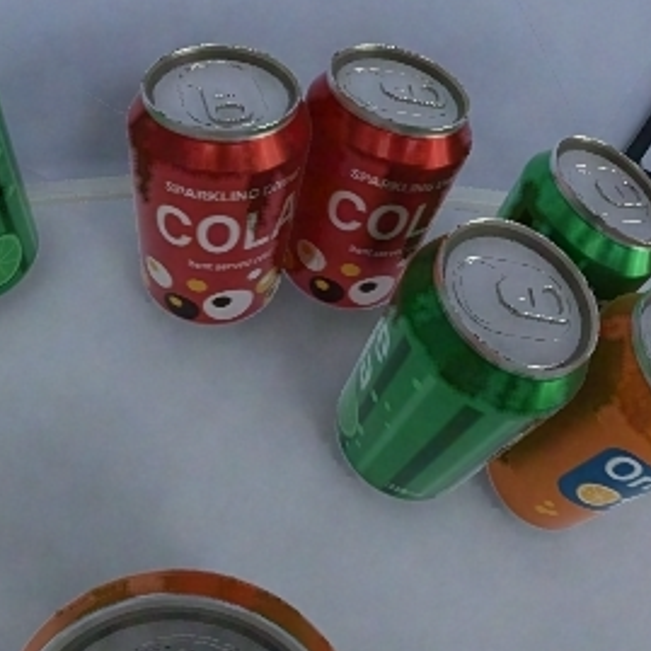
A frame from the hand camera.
What's the 3D distance the spot at column 591, row 310 to the green can located at column 485, row 361? Reply in plain English.
Answer:
My estimate is 45 mm.
What's the 3D distance the spot at column 492, row 412 to the spot at column 499, row 250? Reply in plain English.
Answer:
My estimate is 51 mm.
What's the 3D distance the spot at column 410, row 185 to the spot at column 475, row 376? Reply in plain English.
Answer:
My estimate is 85 mm.
What's the 3D distance the spot at column 444, row 107 to the spot at column 250, row 148? Reply in plain English.
Answer:
My estimate is 79 mm.
Can you tell how far the spot at column 475, row 376 is from the camera? Reply in plain English.
Answer:
About 164 mm.
